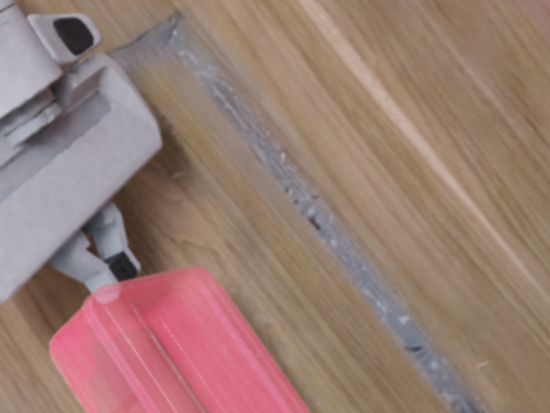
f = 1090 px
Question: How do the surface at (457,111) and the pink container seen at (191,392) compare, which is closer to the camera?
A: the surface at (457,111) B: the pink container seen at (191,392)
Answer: B

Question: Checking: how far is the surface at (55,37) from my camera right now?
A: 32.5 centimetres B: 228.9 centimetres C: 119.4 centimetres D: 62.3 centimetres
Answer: D

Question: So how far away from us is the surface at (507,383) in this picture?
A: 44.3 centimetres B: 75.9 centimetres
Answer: B

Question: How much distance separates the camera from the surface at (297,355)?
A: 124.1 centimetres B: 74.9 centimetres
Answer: B

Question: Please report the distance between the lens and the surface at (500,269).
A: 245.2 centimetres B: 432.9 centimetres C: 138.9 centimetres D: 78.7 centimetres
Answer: D

